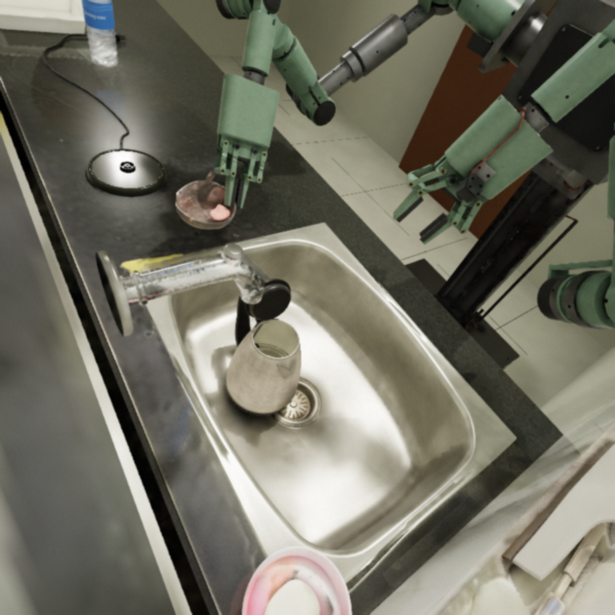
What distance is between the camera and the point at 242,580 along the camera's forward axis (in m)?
0.465

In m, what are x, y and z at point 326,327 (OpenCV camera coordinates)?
(0.047, 0.049, 0.973)

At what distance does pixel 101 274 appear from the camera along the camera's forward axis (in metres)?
0.322

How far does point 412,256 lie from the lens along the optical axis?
226.1 centimetres

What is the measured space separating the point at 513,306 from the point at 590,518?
79.23 inches

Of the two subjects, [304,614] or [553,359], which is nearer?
[304,614]

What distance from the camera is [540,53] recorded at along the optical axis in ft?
2.437

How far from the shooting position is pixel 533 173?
1044mm

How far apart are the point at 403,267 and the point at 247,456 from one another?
53.8 cm

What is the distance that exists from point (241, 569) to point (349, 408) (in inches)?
17.16

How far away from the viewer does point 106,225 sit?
0.764 meters

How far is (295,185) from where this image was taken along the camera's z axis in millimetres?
1012

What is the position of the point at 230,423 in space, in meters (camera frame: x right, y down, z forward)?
(-0.153, 0.229, 0.769)

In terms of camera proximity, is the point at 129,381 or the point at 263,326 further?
the point at 263,326

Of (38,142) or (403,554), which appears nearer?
(403,554)

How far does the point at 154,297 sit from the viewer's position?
0.329m

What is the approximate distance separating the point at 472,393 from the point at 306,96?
28.04 inches
